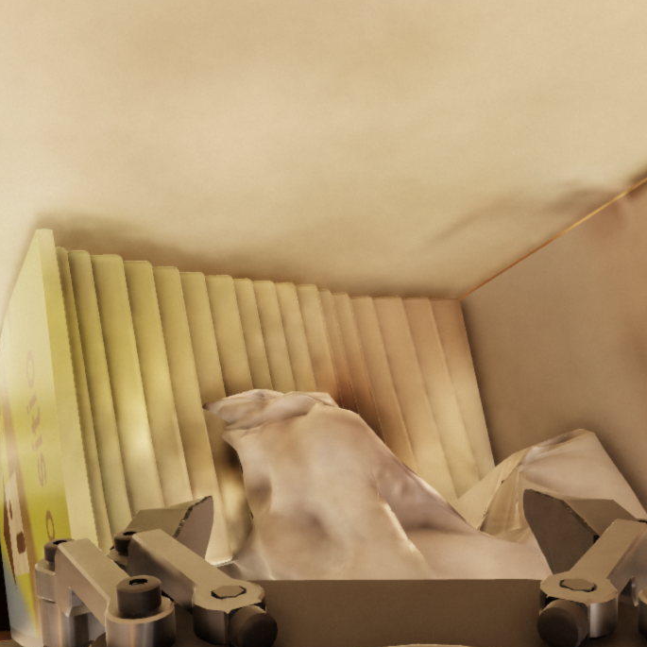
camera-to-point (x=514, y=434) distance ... 386 mm.
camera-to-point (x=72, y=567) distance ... 136 mm.
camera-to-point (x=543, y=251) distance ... 366 mm.
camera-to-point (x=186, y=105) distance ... 216 mm.
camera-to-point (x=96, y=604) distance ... 125 mm.
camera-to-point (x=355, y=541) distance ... 242 mm.
